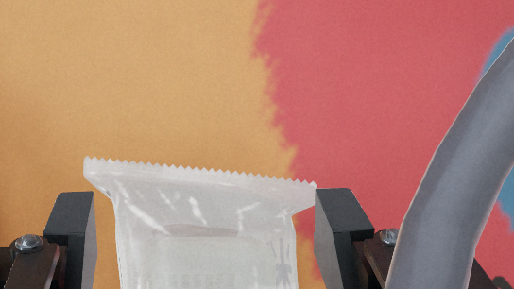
How far away is the clear snack packet located at column 220, row 260 from the hand's fingertips?

About 2.5 inches.

